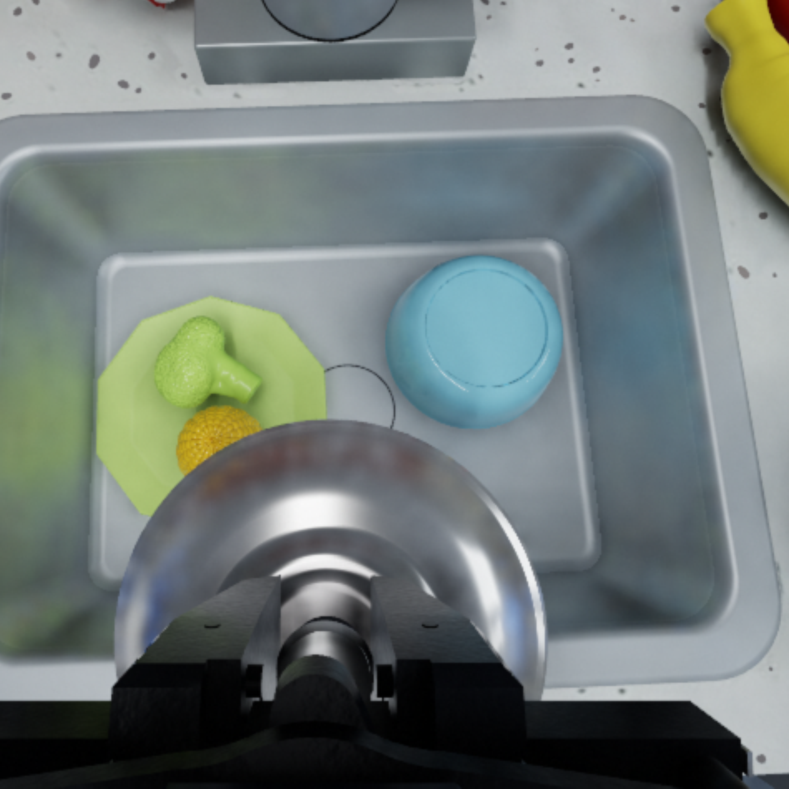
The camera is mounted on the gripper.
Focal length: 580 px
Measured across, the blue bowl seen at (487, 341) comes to 72 millimetres.
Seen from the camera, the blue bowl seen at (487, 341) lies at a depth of 233 millimetres.
